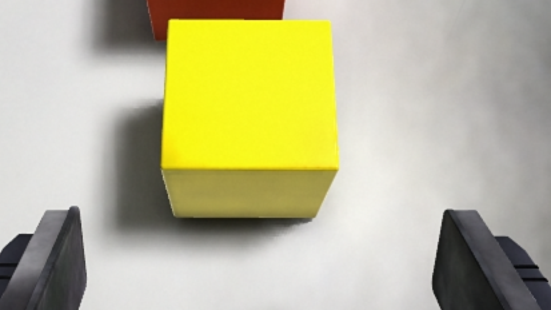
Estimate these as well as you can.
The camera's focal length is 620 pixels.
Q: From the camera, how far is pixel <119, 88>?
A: The depth is 231 mm.
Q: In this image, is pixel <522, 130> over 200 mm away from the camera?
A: yes
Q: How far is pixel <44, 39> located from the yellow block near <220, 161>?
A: Estimated: 111 mm.
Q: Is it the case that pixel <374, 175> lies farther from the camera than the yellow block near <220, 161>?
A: yes
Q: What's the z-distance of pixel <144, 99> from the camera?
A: It's 231 mm away.
